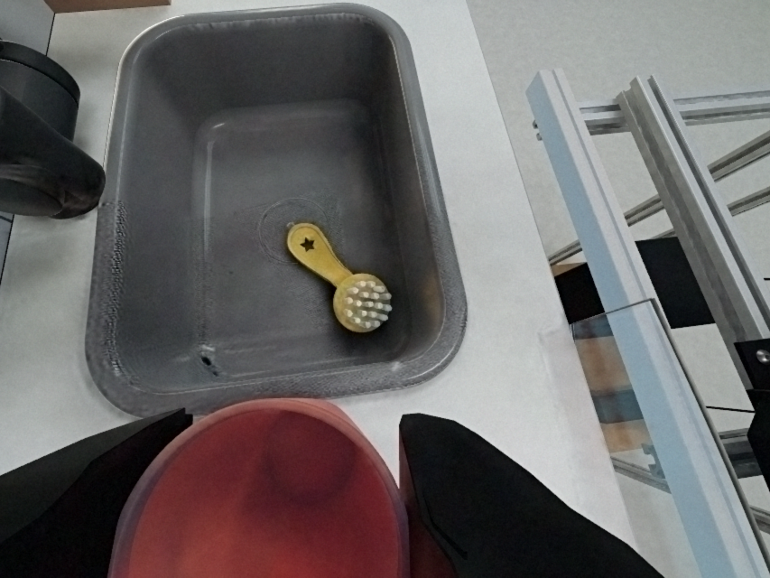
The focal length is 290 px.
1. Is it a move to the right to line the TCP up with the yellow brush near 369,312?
yes
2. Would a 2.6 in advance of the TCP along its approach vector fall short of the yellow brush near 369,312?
yes
